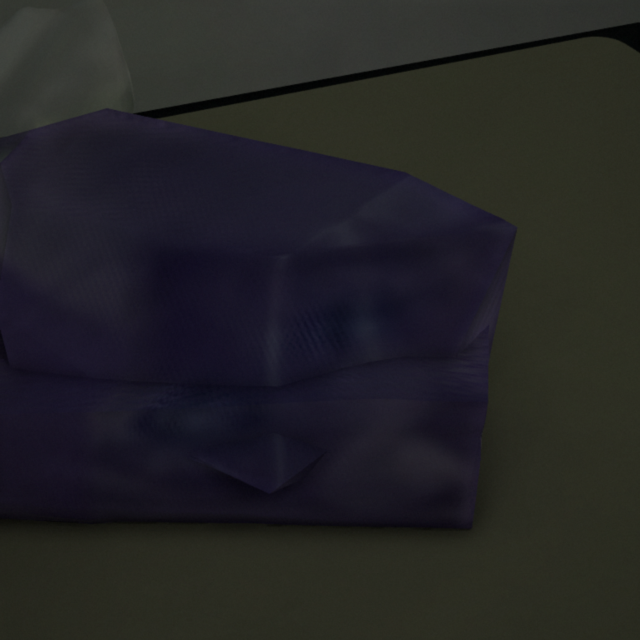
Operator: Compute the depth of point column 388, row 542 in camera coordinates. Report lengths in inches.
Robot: 13.0
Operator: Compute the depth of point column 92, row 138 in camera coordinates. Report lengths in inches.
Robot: 13.8
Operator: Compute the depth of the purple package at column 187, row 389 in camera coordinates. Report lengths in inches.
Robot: 12.6
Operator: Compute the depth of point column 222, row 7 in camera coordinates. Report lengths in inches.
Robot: 30.2
